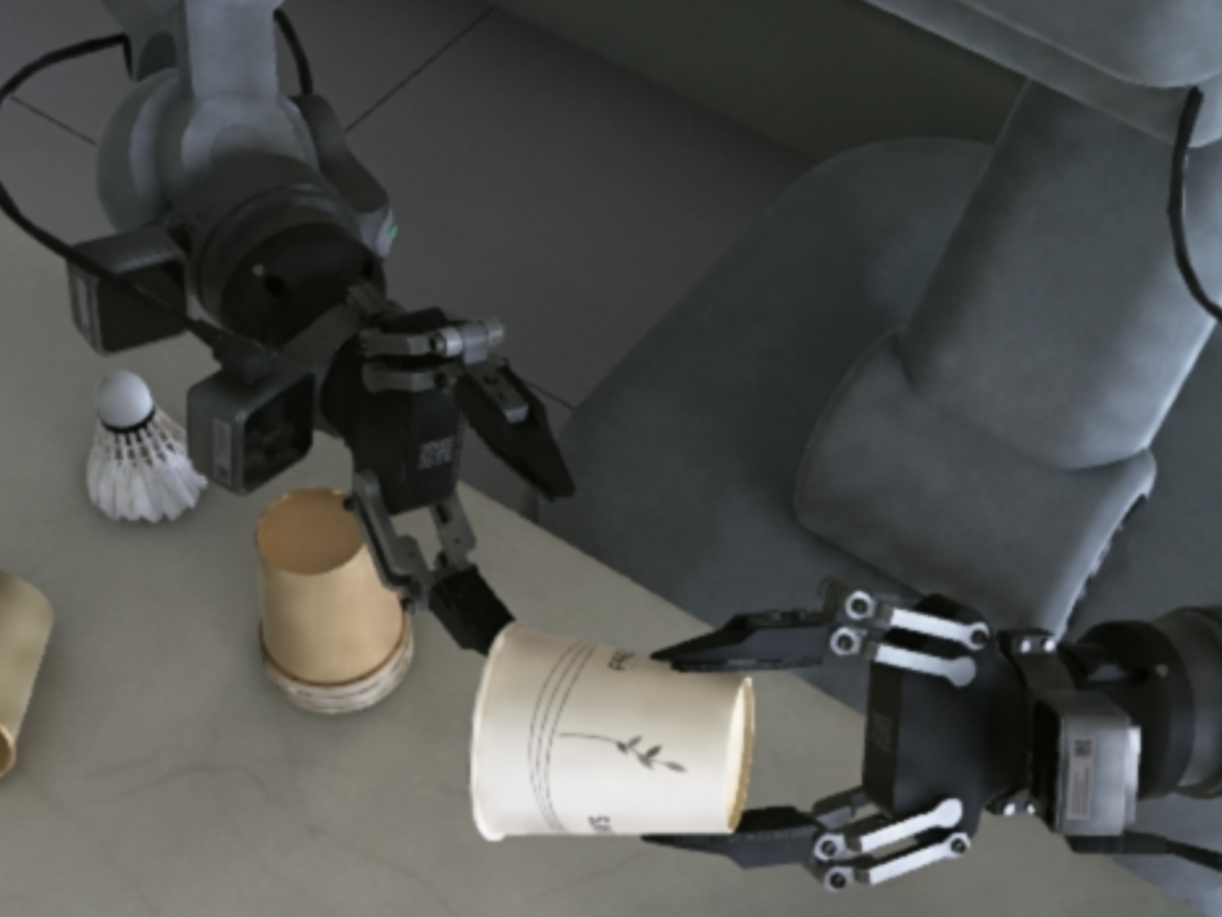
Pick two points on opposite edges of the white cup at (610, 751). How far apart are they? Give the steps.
Physical size ≈ 6.1 cm
Edge pixels: (603, 832), (619, 649)
Apparent size = √((619 − 603)² + (832 − 649)²) = 184 px
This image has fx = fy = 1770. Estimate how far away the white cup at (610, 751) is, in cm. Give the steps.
Depth = focal length × physical size ÷ apparent size = 1770 × 6.1 ÷ 184 = 58.7 cm
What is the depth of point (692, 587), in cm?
115.0
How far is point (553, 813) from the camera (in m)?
0.578
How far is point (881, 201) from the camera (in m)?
1.367
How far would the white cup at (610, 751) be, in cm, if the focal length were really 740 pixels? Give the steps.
Depth = focal length × physical size ÷ apparent size = 740 × 6.1 ÷ 184 = 24.5 cm
